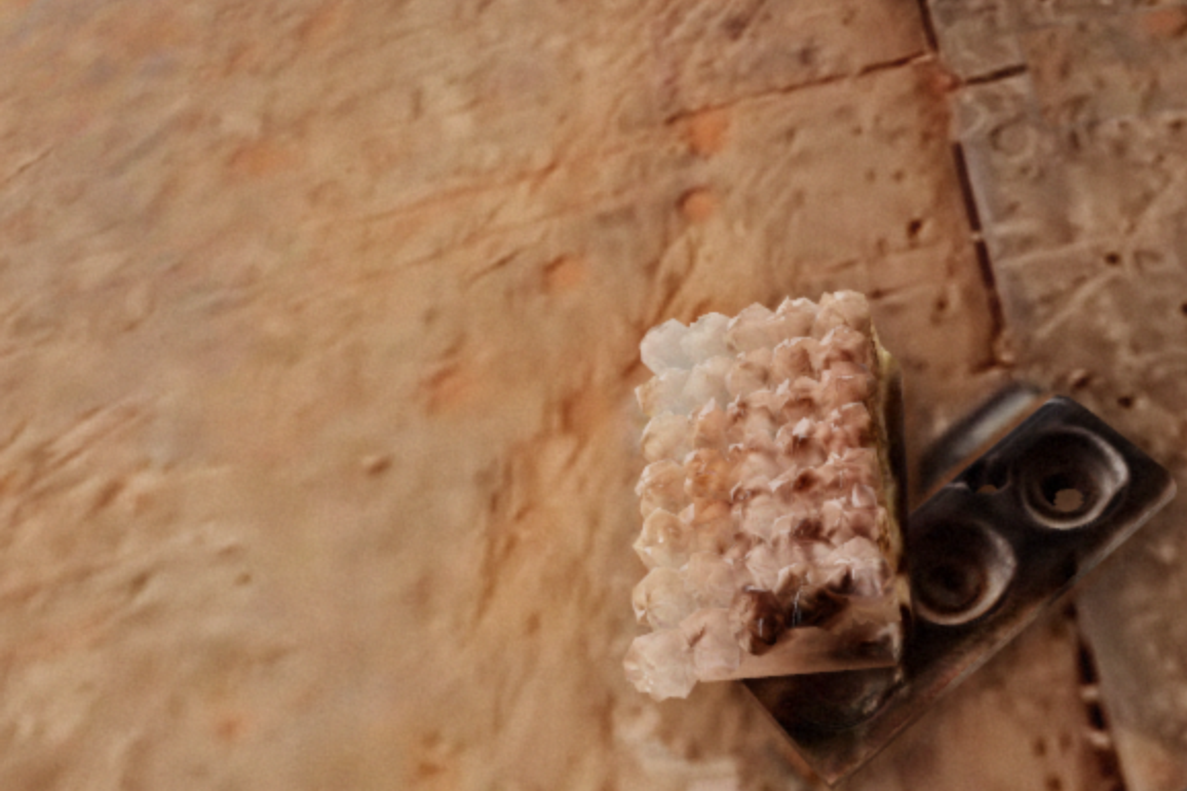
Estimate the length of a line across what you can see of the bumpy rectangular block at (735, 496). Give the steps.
Real span ≈ 5.2 cm
Edge pixels: (639, 500), (907, 490)
Span in pixels = √((907 - 639)² + (500 - 490)²) = 268 px
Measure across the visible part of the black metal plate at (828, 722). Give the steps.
Real span ≈ 8.8 cm
Edge pixels: (780, 734), (1122, 435)
Span in pixels = √((1122 - 780)² + (734 - 435)²) = 454 px
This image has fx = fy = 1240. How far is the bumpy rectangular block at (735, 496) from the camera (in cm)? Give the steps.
Distance = focal length · real span / span in pixels = 1240 · 5.2 / 268 = 24.1 cm
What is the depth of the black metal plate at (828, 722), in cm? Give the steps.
Distance = focal length · real span / span in pixels = 1240 · 8.8 / 454 = 24.0 cm
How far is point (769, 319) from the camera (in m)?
0.255
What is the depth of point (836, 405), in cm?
23.3
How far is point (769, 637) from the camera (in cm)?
21.0
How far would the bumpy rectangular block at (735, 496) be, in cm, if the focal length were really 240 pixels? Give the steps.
Distance = focal length · real span / span in pixels = 240 · 5.2 / 268 = 4.7 cm
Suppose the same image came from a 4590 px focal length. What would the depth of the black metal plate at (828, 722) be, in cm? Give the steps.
Distance = focal length · real span / span in pixels = 4590 · 8.8 / 454 = 89.0 cm
